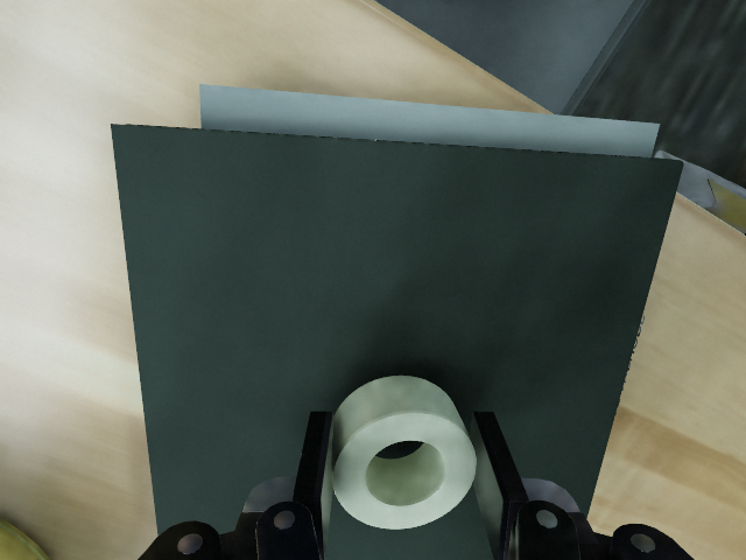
To grasp the cream tape roll, the gripper must open about 4.2 cm.
